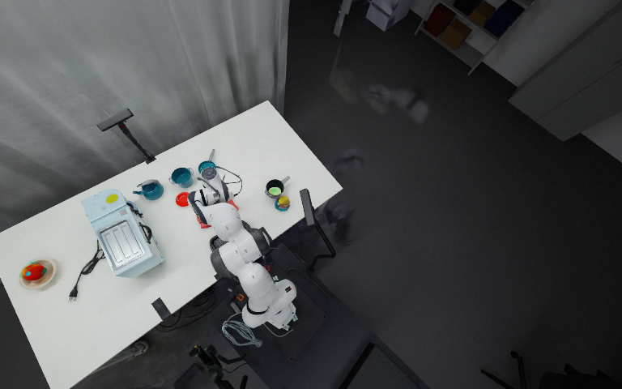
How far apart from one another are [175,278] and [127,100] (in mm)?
1002

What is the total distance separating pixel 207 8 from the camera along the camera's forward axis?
123.1 centimetres

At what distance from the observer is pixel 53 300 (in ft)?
4.229

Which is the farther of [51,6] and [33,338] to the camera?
[33,338]

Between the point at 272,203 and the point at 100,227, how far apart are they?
905 millimetres

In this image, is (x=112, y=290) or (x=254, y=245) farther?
(x=112, y=290)

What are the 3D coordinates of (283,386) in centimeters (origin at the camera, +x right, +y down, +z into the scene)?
(-14.3, 101.2, 132.0)

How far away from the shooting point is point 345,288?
2.294 meters

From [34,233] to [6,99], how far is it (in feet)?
2.399

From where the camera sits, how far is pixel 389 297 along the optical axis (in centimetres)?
232.5

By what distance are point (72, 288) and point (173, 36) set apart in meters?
1.406

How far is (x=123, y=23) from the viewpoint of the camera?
106.1 cm

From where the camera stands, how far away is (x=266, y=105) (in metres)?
1.942

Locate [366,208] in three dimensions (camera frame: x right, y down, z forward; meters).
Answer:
(0.582, 0.149, 2.623)

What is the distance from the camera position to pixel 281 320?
132.4 centimetres

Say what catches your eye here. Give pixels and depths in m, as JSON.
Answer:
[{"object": "silver ridged tray", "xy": [121, 231], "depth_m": 1.276}, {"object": "teal pot", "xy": [185, 175], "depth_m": 1.637}, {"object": "beige bowl", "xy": [52, 272], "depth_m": 1.330}, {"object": "black pot", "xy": [272, 184], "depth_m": 1.695}, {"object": "teal kettle", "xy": [152, 185], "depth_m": 1.579}, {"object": "black power cord", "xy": [74, 292], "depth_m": 1.302}]

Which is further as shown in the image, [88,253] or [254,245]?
[88,253]

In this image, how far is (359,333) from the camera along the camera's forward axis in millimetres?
1470
